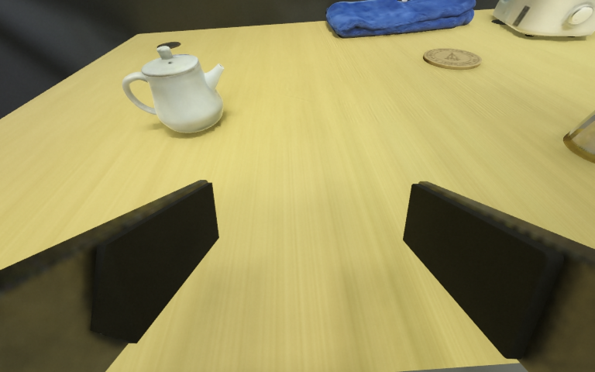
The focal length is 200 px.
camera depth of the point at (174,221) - 64 millimetres
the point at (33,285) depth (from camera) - 33 millimetres
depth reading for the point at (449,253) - 64 millimetres
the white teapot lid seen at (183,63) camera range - 224 millimetres
